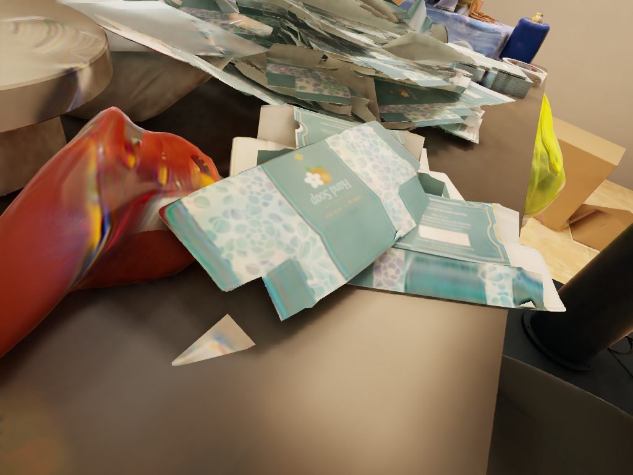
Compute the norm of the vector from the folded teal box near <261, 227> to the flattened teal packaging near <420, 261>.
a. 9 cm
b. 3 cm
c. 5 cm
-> a
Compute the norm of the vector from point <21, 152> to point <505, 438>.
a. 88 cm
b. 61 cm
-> b
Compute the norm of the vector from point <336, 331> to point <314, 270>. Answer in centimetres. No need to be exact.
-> 3 cm.
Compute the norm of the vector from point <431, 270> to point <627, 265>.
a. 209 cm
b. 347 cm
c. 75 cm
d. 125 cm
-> c
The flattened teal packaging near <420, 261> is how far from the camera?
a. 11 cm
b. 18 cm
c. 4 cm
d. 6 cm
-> b
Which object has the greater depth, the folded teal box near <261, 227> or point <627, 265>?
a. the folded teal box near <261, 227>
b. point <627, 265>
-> b
